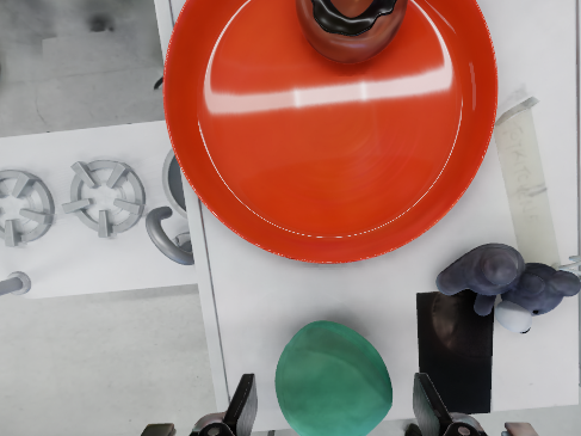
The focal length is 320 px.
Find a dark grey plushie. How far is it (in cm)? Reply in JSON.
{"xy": [520, 287], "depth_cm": 17.6}
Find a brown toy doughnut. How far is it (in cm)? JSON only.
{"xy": [369, 8], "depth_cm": 15.7}
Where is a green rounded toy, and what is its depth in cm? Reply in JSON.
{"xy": [344, 397], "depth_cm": 15.7}
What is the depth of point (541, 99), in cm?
19.2
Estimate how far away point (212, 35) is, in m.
0.185
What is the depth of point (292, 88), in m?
0.189
